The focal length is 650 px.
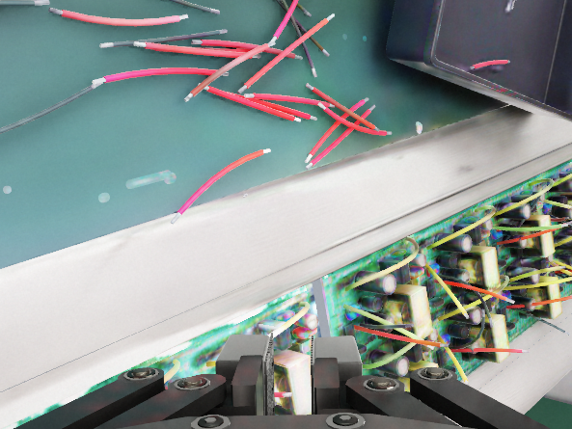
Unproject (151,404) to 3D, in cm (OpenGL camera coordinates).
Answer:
(-1.9, -2.7, -9.7)

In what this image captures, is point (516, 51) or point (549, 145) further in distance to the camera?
point (549, 145)

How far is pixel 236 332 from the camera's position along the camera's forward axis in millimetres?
276

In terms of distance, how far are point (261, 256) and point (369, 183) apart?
0.074m

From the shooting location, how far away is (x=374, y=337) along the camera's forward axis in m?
0.333

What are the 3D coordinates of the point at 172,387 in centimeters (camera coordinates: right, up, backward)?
(-1.7, -2.6, -10.4)

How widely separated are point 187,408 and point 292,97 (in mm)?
187

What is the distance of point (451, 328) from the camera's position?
371 millimetres

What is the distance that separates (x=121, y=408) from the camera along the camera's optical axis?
100 millimetres

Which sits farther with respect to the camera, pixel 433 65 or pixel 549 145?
pixel 549 145

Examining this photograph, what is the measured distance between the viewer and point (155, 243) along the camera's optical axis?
0.243 meters

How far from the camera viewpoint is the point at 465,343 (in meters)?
0.369

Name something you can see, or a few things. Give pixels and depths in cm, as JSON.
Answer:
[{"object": "red wire", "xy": [62, 13], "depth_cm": 20.5}, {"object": "black tray", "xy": [476, 1], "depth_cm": 32.9}]

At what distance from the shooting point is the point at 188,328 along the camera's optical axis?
25.4 cm

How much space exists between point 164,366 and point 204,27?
129 millimetres

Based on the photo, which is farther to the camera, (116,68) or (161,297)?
(161,297)

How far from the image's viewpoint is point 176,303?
250 mm

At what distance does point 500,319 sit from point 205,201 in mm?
208
